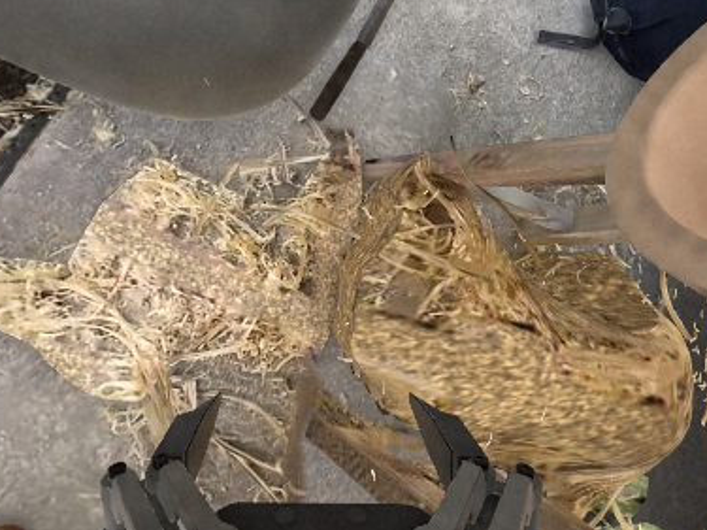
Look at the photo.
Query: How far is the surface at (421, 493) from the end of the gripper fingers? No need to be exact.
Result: 0.28 metres
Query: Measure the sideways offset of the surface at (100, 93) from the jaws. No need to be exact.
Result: 0.21 metres left
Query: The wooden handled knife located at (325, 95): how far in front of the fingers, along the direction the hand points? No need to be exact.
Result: 0.36 metres
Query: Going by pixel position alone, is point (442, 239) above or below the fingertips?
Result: above
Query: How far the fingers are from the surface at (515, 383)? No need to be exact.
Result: 0.28 metres
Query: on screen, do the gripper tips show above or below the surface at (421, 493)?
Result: above
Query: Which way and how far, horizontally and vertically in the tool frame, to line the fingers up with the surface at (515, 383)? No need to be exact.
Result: 0.20 metres right, 0.08 metres down
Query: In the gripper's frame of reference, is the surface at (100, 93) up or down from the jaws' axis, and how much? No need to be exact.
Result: 0.21 metres up
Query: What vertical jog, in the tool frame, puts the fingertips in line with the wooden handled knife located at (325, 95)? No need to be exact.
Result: 0.25 metres up
